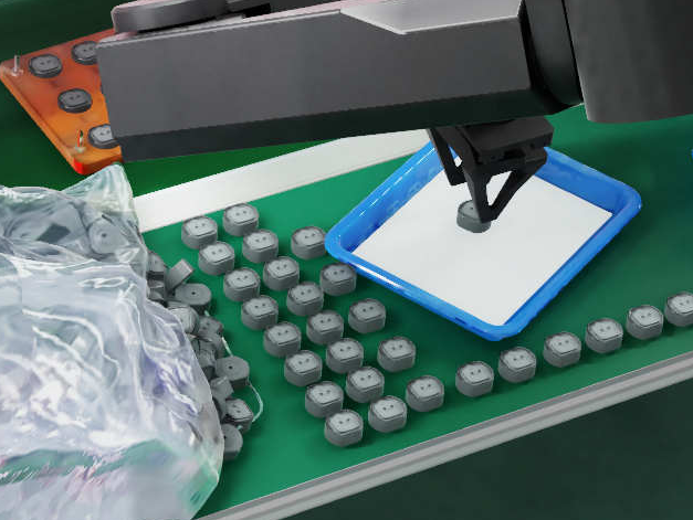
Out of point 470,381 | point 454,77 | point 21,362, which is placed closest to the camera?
point 454,77

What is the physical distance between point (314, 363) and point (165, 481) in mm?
183

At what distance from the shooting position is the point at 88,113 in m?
2.331

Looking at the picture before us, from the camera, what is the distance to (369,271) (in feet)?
7.150

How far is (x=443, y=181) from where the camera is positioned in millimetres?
2297

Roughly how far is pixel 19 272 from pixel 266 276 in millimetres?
256

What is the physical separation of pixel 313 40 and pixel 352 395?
1.269ft

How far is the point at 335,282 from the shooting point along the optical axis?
2.182 metres

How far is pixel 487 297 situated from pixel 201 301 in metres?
0.224

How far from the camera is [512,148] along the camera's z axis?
2151 millimetres

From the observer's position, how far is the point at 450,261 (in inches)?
87.61

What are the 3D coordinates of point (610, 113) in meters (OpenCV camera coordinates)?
(0.158, -0.088, 1.694)

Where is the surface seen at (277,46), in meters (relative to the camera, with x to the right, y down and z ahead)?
(-0.044, -0.136, 1.815)

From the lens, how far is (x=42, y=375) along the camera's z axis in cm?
194.7

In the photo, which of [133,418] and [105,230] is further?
[105,230]

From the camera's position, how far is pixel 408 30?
5.791ft

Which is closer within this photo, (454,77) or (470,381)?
(454,77)
